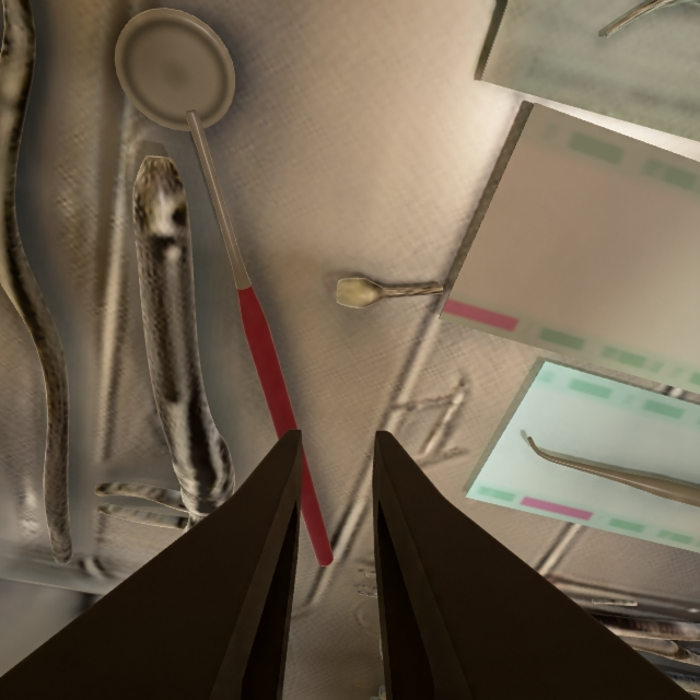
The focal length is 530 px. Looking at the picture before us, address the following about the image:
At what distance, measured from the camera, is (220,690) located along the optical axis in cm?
4.7

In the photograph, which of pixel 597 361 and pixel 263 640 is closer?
pixel 263 640

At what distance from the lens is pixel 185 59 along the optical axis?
0.096 meters

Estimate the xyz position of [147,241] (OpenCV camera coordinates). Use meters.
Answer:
(-0.040, -0.022, 0.105)

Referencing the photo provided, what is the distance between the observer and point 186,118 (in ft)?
0.340

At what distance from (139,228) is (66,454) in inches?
2.98

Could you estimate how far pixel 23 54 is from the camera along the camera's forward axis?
0.319ft

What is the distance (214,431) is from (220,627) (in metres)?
0.089

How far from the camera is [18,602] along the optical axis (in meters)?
0.167

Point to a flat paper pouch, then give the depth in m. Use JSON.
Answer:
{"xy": [540, 273], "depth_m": 0.121}

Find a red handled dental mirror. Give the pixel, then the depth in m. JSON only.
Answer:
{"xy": [158, 78], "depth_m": 0.098}

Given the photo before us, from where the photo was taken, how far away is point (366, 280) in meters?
0.121

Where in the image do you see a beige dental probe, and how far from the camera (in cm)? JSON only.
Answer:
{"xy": [662, 486], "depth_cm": 14.8}

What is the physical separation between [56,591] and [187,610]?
15.3 centimetres

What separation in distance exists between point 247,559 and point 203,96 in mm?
84

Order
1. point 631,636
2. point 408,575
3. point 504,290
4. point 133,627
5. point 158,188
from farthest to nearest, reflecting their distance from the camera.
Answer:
point 631,636, point 504,290, point 158,188, point 408,575, point 133,627

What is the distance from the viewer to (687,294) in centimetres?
12.4

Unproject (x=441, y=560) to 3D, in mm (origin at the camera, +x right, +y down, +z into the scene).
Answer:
(11, 25, 64)

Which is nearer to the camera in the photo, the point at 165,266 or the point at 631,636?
the point at 165,266

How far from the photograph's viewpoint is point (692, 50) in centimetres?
9.8
